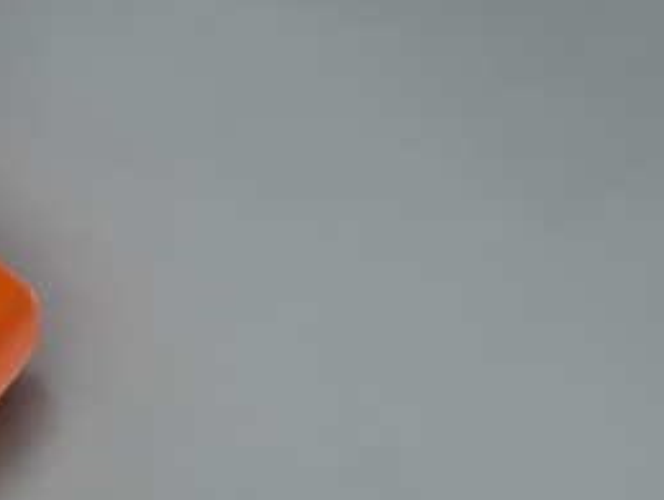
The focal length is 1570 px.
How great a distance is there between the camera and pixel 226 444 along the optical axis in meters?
0.155

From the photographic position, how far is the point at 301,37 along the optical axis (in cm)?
19.1

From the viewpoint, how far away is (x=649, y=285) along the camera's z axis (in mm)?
177

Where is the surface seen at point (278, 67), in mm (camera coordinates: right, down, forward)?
(-6, -22, 187)

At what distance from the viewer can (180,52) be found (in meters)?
0.186

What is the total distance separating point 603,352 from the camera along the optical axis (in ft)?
0.559

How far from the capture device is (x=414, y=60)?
0.631 feet

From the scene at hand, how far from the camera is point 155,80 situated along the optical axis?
18.3cm

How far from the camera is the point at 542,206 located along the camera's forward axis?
181mm

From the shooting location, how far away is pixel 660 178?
0.615ft

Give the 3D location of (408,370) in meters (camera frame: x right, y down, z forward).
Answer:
(0.008, 0.012, 0.164)
